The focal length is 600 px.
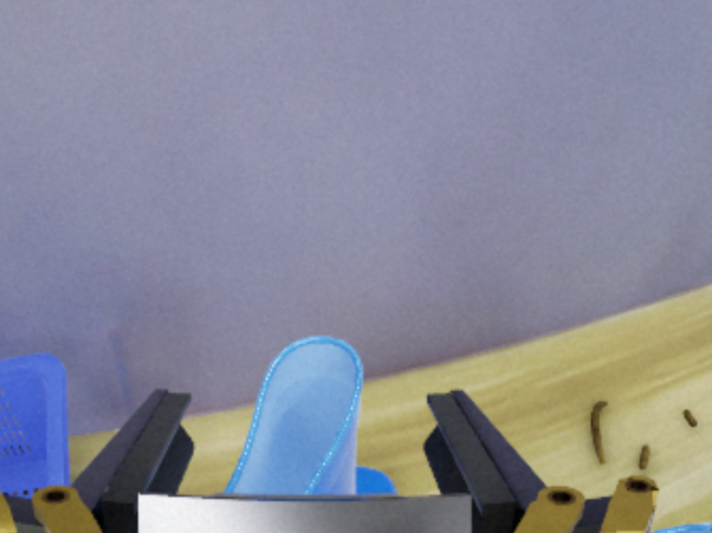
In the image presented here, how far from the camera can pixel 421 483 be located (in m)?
0.447

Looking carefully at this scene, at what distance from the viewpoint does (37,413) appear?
40.4 centimetres

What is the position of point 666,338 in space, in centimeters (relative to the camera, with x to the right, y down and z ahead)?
(32.6, 7.8, 56.8)

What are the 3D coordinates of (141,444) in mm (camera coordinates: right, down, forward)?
(-54, 46, 142)

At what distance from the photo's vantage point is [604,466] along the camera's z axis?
0.458m

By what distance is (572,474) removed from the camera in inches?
17.82

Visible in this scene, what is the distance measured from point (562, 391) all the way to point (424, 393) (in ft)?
0.423

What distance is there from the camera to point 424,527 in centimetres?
4.5

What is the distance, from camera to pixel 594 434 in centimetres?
47.5

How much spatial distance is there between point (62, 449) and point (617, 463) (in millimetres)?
428

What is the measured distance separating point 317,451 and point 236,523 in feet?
0.644

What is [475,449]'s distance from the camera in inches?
5.77

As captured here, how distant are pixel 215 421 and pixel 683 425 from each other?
42.0cm

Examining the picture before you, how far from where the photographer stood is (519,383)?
0.525 meters

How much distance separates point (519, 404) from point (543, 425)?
2.9 centimetres

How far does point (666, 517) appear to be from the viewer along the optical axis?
418mm

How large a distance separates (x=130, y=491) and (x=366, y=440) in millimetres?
373

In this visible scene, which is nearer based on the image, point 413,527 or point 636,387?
point 413,527

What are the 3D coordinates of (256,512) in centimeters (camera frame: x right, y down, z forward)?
(-0.8, 2.0, 4.4)
